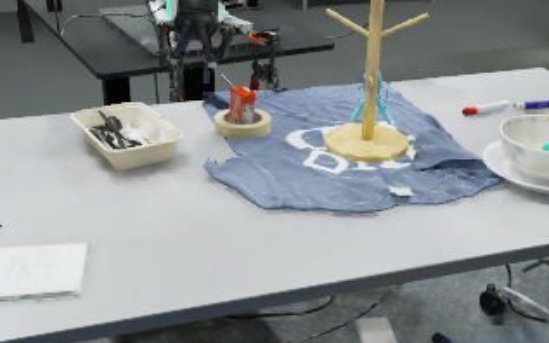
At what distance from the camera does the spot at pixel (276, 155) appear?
About 1.48 metres
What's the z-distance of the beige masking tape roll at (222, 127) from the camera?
About 1.55 metres
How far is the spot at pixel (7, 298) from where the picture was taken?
About 1.05 metres
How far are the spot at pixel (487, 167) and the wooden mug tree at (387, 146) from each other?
About 0.19 metres
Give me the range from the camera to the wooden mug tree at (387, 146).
About 1.50 metres
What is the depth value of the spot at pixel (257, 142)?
About 1.53 metres
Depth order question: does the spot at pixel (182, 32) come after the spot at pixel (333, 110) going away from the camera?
No
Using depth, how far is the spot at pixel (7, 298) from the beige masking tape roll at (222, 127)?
About 0.62 metres
